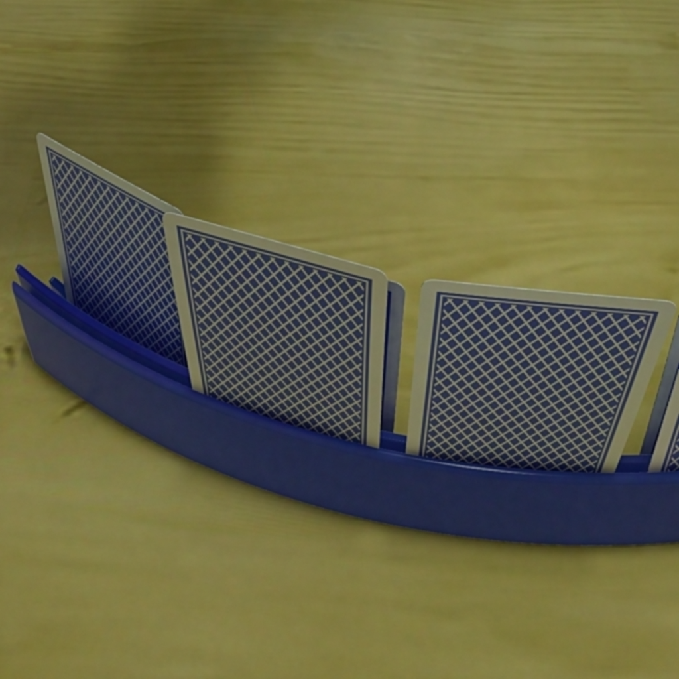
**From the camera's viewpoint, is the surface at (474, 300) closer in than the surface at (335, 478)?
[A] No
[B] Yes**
[B] Yes

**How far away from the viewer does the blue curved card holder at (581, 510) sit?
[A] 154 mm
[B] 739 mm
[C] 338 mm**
[C] 338 mm

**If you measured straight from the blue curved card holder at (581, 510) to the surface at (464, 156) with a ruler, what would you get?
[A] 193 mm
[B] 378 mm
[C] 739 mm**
[A] 193 mm

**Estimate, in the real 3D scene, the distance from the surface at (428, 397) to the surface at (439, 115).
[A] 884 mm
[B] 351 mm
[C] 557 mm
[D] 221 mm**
[D] 221 mm

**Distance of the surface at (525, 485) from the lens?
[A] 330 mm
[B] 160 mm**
[A] 330 mm

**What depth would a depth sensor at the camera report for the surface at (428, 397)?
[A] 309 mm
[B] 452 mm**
[A] 309 mm

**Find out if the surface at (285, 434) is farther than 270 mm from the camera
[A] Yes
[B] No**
[A] Yes

